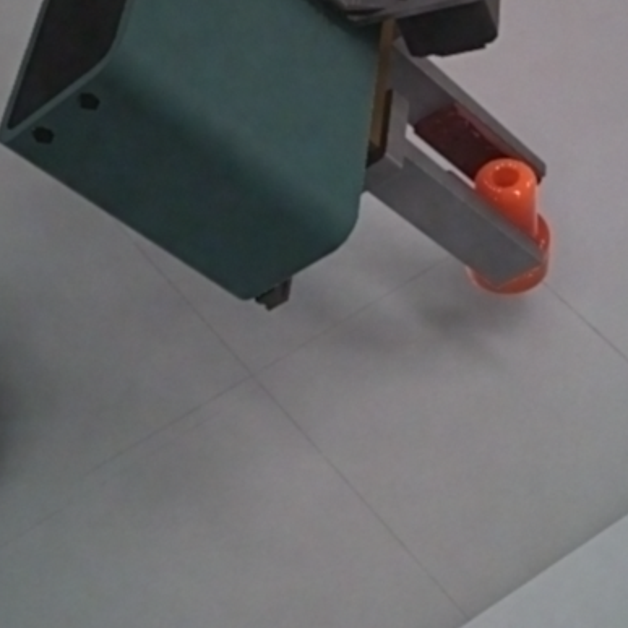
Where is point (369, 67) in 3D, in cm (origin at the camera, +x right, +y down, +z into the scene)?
(1.4, -6.2, 40.6)

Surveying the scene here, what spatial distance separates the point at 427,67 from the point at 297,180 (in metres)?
0.102

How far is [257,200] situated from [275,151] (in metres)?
0.012

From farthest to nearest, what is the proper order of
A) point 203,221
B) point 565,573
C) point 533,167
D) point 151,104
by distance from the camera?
1. point 533,167
2. point 565,573
3. point 203,221
4. point 151,104

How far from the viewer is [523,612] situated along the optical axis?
43.2 centimetres

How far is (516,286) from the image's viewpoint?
0.476 m

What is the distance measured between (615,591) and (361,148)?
14.1 cm

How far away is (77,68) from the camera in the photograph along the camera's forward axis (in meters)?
0.349

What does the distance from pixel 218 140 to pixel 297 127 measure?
26mm

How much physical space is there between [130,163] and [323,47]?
0.064 metres

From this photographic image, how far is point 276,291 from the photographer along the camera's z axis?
15.33 inches

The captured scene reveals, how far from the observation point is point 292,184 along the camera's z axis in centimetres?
36.5

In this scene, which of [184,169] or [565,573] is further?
[565,573]

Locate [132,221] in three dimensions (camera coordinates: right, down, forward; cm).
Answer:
(-4.2, -2.1, 37.4)

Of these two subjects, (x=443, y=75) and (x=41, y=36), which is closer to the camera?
(x=41, y=36)

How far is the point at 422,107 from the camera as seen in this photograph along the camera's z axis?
18.14 inches

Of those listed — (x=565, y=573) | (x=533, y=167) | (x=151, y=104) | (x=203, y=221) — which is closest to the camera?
(x=151, y=104)

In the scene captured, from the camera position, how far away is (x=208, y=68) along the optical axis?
355 mm

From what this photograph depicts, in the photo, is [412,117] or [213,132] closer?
[213,132]

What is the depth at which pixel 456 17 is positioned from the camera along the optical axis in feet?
1.313

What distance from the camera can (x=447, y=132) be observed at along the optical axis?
0.463 meters

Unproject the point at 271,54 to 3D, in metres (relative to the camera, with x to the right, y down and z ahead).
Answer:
(-0.010, -0.061, 0.376)

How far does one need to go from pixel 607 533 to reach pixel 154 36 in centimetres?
19.3
